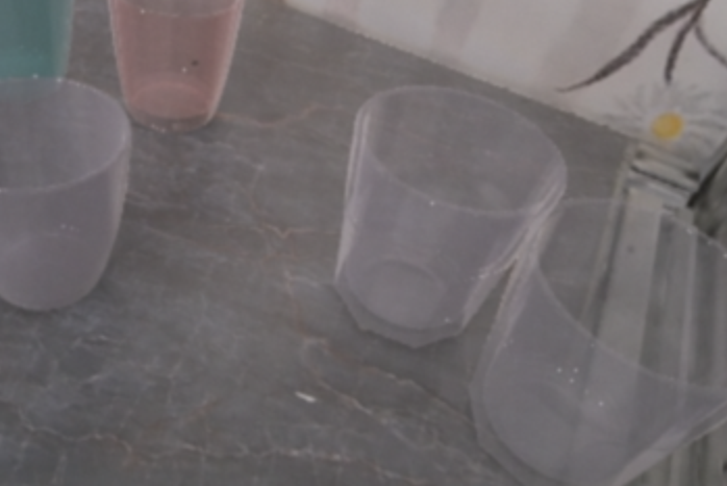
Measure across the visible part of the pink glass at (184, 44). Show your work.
Real size ≈ 6.5 cm
Edges: (115, 44), (235, 44)
Size in the image = 235 - 115 = 120 px
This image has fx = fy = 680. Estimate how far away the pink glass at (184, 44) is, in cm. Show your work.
Distance = focal length · real size / size in the image = 680 · 6.5 / 120 = 36.8 cm
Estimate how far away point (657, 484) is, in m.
0.29
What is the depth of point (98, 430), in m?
0.25
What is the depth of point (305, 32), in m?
0.52
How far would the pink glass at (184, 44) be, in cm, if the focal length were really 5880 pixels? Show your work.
Distance = focal length · real size / size in the image = 5880 · 6.5 / 120 = 318.5 cm
